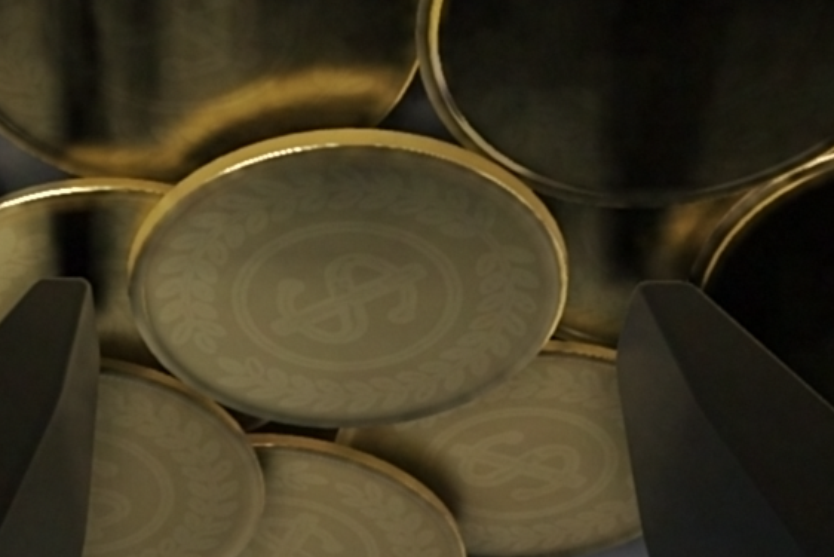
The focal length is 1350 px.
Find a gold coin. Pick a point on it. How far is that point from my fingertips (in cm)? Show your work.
Where the fingertips would meet: at (360, 307), depth ≈ 10.4 cm
Gold coin: at (410, 296), depth ≈ 10.3 cm
Forward = object depth - fingertip depth = 10.3 - 10.4 = -0.1 cm
Right of the fingertips ≈ 0.4 cm
Down from the fingertips ≈ -0.1 cm
Total distance = √(forward² + right² + down²) = √((-0.1)² + 0.4² + (-0.1)²) = 0.4 cm
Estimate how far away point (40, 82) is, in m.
0.094
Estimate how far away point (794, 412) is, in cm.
8.5
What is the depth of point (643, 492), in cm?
9.9
